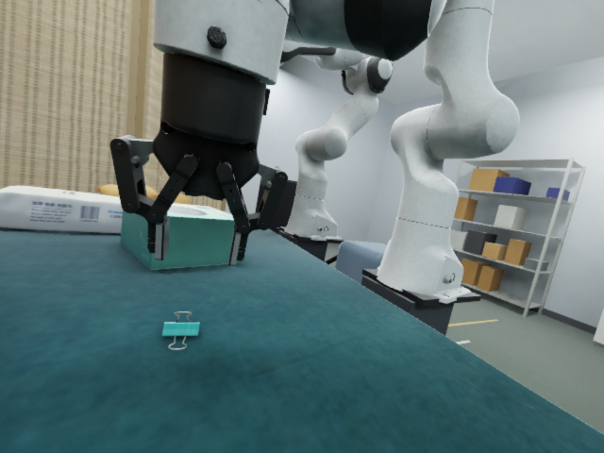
Q1. Along the viewing direction, how far away is the white tissue pack @ (35,212)?
A1. 19.8 in.

Q2. Along the viewing direction, how far away is the teal binder clip @ (174,329)?
A2. 10.4 in.

Q3. Along the viewing direction, how far away is the spot at pixel (210,74)?
A3. 7.1 in.

Q4. Along the viewing direction, how far away is the spot at pixel (427,345)?
A4. 13.0 in.

Q5. Along the viewing direction, how far away is the spot at pixel (453,117)?
A5. 18.2 in.

